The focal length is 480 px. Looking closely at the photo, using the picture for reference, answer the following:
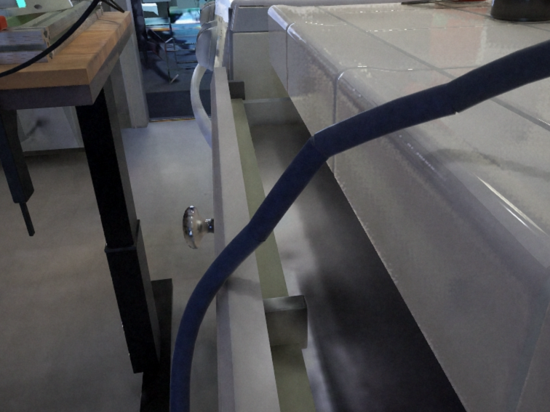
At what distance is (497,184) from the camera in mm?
108

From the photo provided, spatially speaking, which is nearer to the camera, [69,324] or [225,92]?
[225,92]

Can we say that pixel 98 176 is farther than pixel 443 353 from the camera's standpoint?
Yes

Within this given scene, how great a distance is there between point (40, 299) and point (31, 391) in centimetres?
39.2

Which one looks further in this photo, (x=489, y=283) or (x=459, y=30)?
(x=459, y=30)

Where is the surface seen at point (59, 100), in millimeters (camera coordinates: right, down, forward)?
(-257, -125, 582)

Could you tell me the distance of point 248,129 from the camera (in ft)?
1.277

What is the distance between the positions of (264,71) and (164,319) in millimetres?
934

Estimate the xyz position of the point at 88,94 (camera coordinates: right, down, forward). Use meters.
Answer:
(-0.223, -0.134, 0.584)

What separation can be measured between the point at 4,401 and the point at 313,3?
1.216 meters

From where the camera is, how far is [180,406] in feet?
0.613

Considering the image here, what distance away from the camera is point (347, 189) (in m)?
0.213

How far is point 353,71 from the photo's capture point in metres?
0.210

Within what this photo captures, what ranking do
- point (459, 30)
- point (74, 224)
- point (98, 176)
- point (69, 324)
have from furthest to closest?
point (74, 224) > point (69, 324) > point (98, 176) > point (459, 30)

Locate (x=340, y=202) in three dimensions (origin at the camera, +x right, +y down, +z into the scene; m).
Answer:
(0.044, -0.002, 0.325)

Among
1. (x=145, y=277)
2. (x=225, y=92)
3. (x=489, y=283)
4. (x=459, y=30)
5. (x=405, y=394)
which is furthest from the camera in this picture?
(x=145, y=277)

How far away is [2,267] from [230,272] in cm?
182.8

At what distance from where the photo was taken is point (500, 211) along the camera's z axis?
99 mm

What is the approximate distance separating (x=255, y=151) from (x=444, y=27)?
0.173 metres

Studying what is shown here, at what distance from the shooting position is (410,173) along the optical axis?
0.454 feet

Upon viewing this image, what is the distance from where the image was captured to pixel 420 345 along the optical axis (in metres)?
0.206

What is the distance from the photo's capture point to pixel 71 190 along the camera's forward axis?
2263 mm
